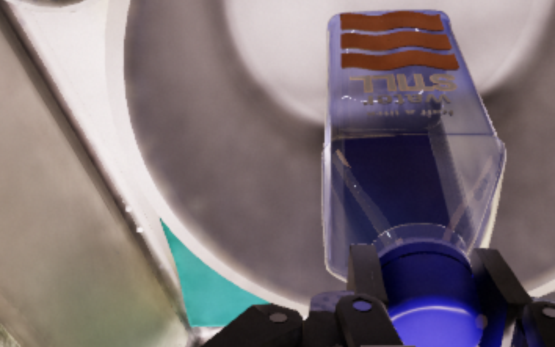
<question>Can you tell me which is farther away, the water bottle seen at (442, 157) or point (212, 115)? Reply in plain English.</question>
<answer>I'd go with point (212, 115).</answer>
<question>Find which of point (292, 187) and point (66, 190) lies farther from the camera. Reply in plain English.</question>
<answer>The farther one is point (66, 190).</answer>
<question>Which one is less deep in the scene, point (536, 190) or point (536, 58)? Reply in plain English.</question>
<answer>Looks like point (536, 190).</answer>
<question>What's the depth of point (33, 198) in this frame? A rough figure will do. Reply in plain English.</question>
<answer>Looks like 0.31 m.</answer>
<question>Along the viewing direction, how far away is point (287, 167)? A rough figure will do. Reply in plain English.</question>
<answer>About 0.30 m.</answer>
